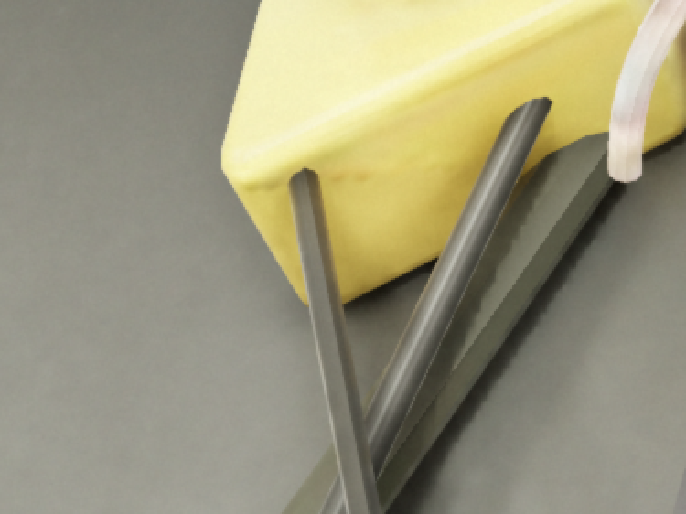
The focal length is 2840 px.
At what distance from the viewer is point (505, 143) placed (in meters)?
0.431

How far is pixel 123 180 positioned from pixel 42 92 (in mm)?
28

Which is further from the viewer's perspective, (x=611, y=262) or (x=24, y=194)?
(x=24, y=194)

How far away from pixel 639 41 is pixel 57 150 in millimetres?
169

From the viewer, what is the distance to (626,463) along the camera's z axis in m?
0.425

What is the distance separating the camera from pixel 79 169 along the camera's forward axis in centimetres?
49.0

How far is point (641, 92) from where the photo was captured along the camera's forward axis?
1.150 ft

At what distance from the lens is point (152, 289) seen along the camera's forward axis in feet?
1.542

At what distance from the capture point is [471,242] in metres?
0.425

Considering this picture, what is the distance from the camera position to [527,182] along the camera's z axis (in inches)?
17.41

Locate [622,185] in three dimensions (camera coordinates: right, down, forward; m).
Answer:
(0.045, -0.011, 0.453)

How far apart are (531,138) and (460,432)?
0.047 m

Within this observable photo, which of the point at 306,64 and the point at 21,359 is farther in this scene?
the point at 21,359

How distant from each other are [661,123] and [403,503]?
73 mm

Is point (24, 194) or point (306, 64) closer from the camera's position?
point (306, 64)

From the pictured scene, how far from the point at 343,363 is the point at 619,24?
0.237 feet

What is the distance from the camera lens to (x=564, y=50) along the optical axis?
0.428 metres

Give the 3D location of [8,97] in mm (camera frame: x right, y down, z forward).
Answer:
(-59, -28, 504)

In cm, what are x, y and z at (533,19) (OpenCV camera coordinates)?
(2.8, -3.5, 42.3)

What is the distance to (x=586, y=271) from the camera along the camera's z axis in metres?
0.446

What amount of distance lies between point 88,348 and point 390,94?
77 mm
